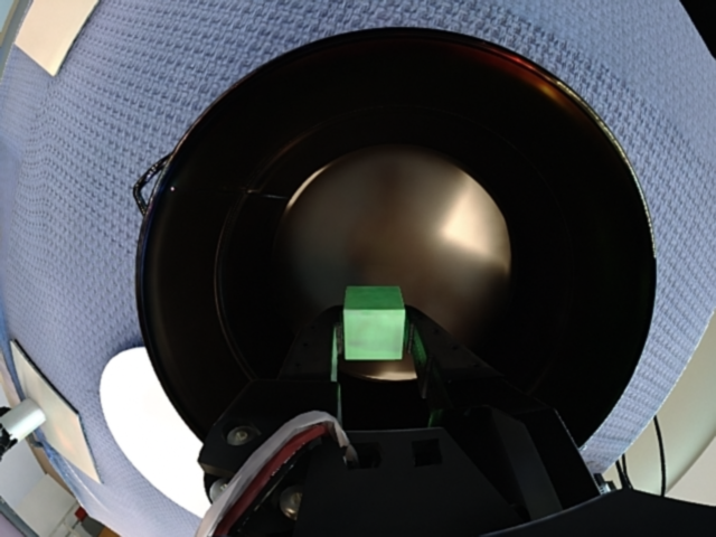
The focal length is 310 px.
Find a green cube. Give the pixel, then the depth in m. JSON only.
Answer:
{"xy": [384, 309], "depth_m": 0.099}

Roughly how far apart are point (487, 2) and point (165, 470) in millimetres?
464

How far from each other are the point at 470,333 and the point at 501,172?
3.51 inches

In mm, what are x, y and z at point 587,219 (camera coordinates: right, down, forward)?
(80, -17, 86)

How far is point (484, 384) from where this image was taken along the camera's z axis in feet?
0.224

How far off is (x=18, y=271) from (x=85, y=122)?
21.1cm

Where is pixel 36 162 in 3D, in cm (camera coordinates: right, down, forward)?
(-29.1, -9.6, 15.8)

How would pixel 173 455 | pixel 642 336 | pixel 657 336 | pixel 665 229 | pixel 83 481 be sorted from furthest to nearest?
pixel 83 481, pixel 173 455, pixel 657 336, pixel 665 229, pixel 642 336

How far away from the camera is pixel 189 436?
0.211 m

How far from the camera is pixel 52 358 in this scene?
219 millimetres

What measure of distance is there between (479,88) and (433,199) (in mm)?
75

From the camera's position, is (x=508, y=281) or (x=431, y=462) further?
(x=508, y=281)

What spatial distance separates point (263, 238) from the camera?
0.147 m

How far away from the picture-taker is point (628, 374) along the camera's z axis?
0.244ft

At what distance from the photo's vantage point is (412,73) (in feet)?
0.235

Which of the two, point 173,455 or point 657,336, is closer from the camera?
point 657,336

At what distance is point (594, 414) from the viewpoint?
8.3 centimetres

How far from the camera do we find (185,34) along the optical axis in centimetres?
13.0
